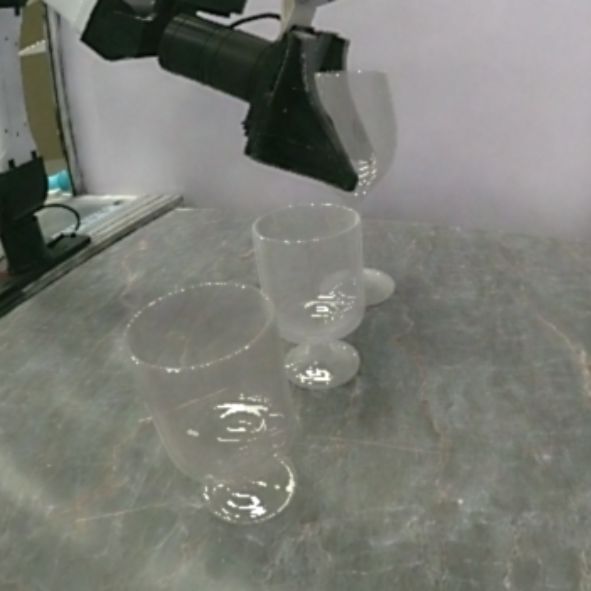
[request] Point (369, 563) and point (514, 352): which is further from the camera? Tell me briefly.
[reply] I'd go with point (514, 352).
[request] From this vantage point, how far off is point (522, 160)? Tell me briefly.
[reply] Its depth is about 52.0 cm.
[request] What distance separates point (182, 71) from the camera? Tell me briefly.
[reply] 35.2 cm or so.
[request] So how far away from us is point (408, 529) in this picture? Tell me briefly.
[reply] About 20.8 cm from the camera.
[request] Taking depth into account, what's the distance between point (408, 529) and point (182, 71)? Tell me briefly.
[reply] About 37.5 cm.
[request] Please report the distance between the lens and point (76, 317). Tell me briefly.
[reply] I'd estimate 44.7 cm.
